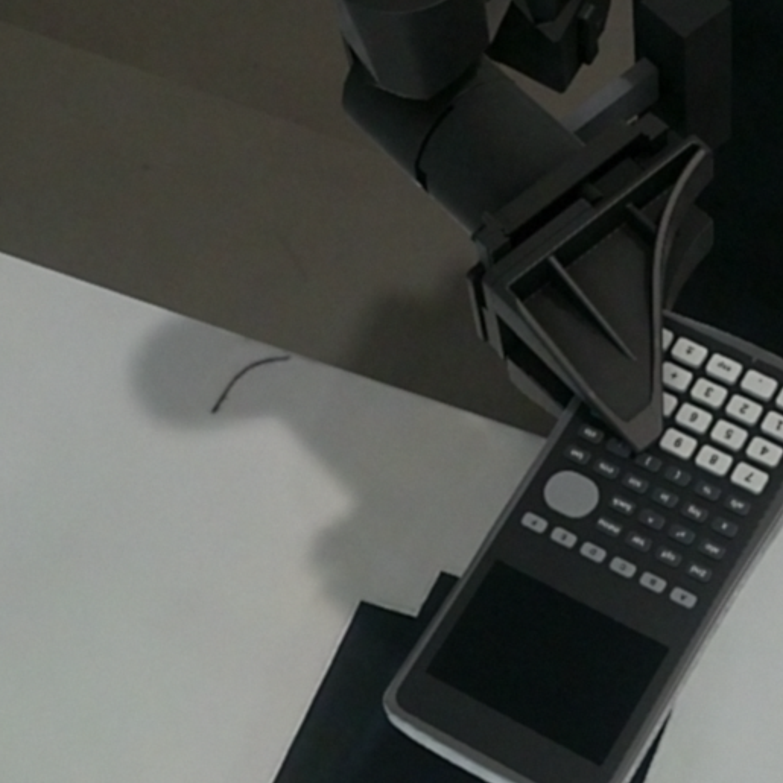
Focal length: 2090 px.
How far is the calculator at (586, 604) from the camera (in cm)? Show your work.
Actual size: about 18.8 cm
Endpoints: (482, 778), (745, 342)
Apparent size = sqrt((745 - 482)^2 + (778 - 342)^2) = 509 px
Depth = focal length * actual size / apparent size = 2090 * 18.8 / 509 = 77.2 cm
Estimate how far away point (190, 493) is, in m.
0.952
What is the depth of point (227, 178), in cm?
197.1
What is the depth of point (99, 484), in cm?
95.6
